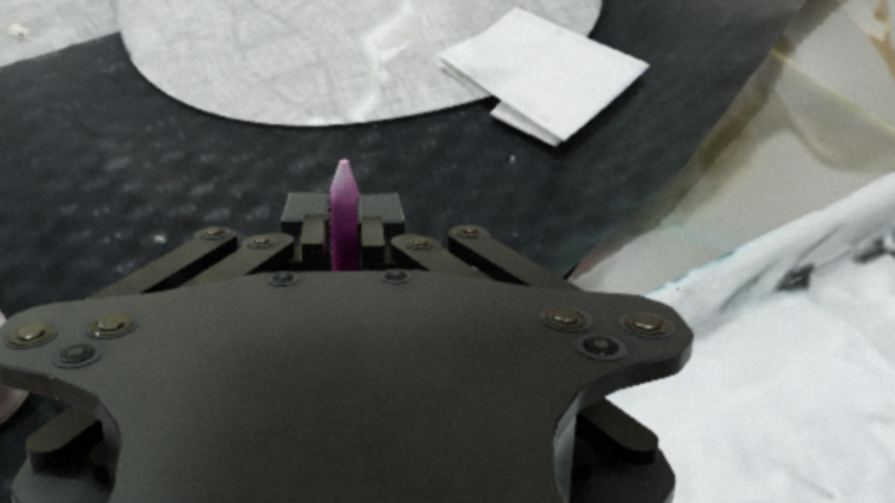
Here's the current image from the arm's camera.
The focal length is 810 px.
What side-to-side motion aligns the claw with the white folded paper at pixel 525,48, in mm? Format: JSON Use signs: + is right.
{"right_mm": 110}
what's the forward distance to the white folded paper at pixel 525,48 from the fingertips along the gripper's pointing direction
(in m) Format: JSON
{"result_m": 0.332}
